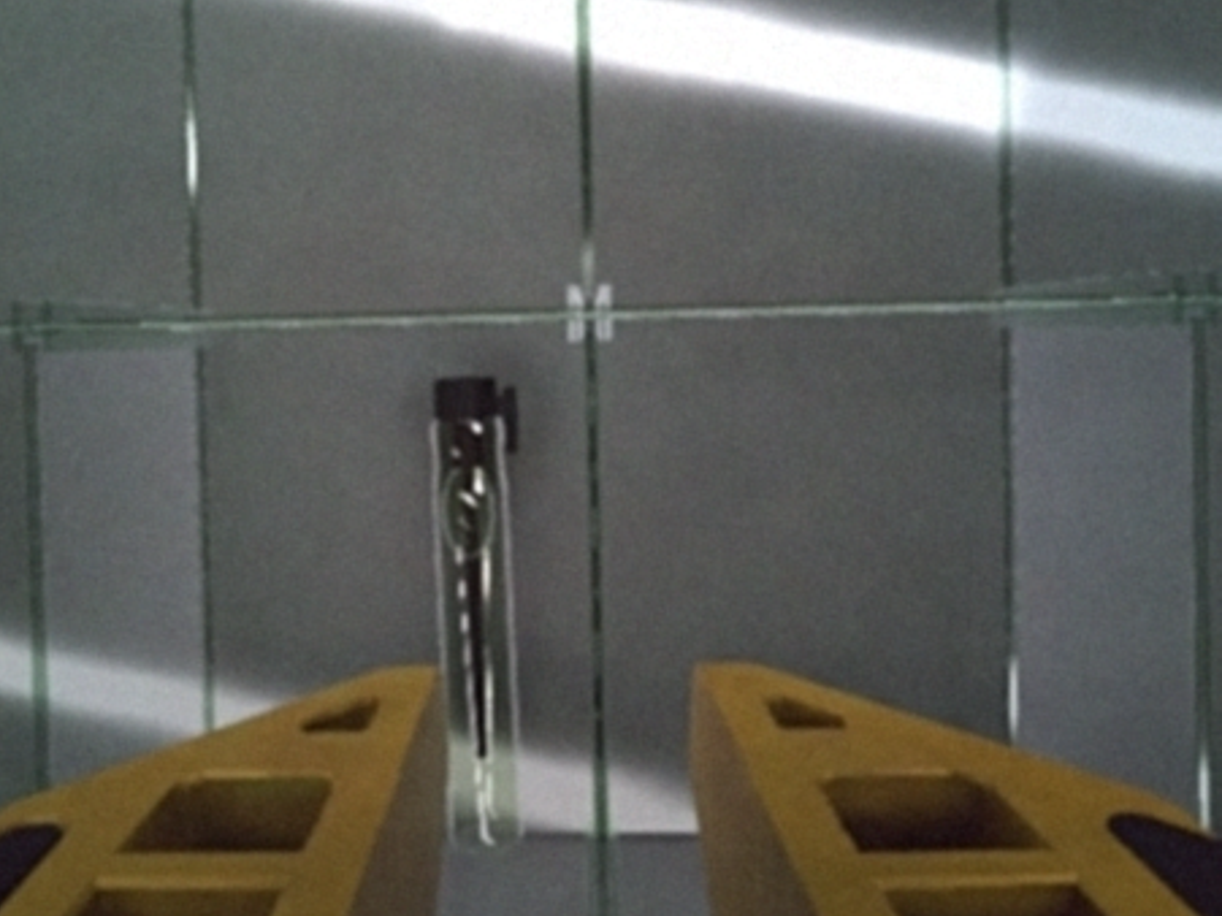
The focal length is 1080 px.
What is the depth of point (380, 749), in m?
0.08
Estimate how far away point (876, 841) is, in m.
0.07
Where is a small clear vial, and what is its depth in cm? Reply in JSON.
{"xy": [467, 508], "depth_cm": 11.8}
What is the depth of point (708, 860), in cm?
9.1
